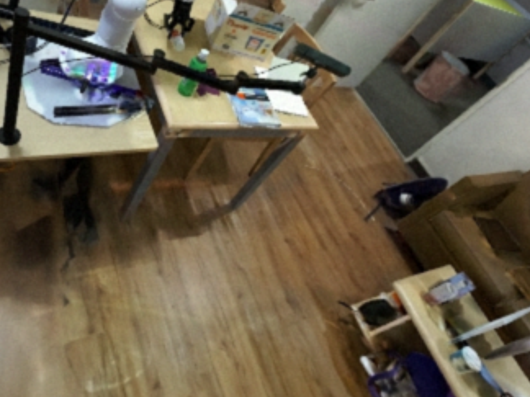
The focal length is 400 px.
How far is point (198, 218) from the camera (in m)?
2.20
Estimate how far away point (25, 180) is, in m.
1.91
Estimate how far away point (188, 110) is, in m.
1.54
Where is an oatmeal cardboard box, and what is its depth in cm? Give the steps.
Pixel: (254, 26)
Edges: (212, 7), (282, 32)
Span in the image = √((282 - 212)² + (32 - 7)²) = 74 px
Actual span ≈ 35.0 cm
Distance = focal length × actual span / span in the image = 400 × 35.0 / 74 = 189.2 cm
